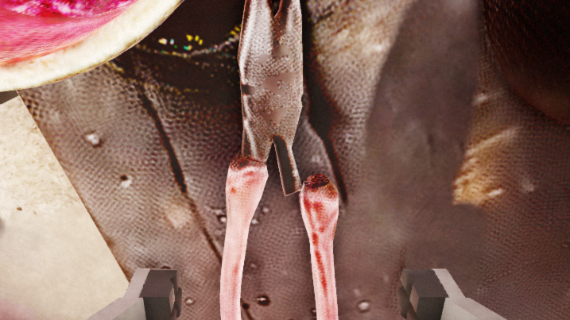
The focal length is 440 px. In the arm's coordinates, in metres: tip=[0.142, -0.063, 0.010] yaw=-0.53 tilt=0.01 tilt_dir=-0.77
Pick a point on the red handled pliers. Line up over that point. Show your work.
Red handled pliers: pixel (268, 35)
Spot straight below the gripper: (282, 205)
Error right in the image ≈ -0.008 m
Error up in the image ≈ 0.080 m
Image right, in the arm's axes = (cos(yaw), sin(yaw)) = (cos(-0.53), sin(-0.53)) = (0.863, -0.506)
Image up, in the arm's axes = (-sin(yaw), cos(yaw)) = (0.506, 0.863)
Move = error right × image right + error up × image up = -0.008 × (0.863, -0.506) + 0.080 × (0.506, 0.863) = (0.034, 0.073) m
New position = tip + move = (0.142, -0.063) + (0.034, 0.073) = (0.176, 0.010) m
Distance to move = √(0.034² + 0.073²) = 0.081 m
Lined up before moving (within 0.02 m)? 0.081 ≥ 0.02, so no
